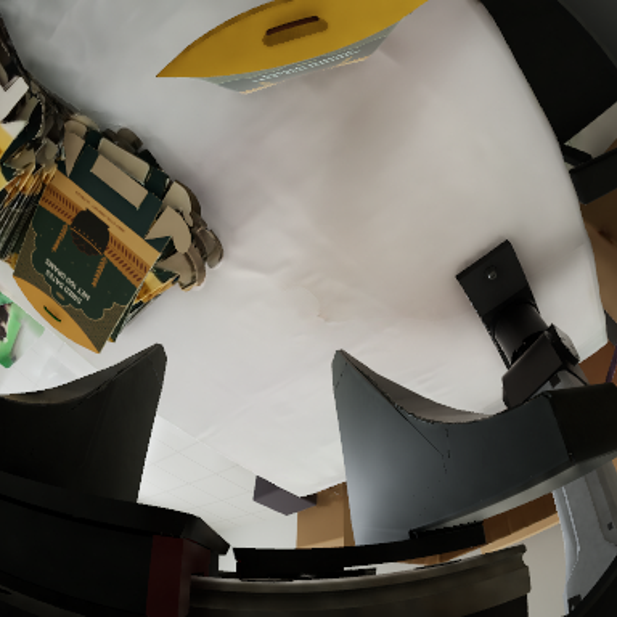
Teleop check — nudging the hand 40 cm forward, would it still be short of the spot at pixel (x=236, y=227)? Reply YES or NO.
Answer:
NO
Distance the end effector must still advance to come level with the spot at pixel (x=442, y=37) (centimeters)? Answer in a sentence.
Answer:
Counting only the direction the gripper points, the spot at pixel (x=442, y=37) is ahead of the jaw tips by 24 cm.
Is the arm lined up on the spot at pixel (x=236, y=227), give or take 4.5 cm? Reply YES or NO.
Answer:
NO
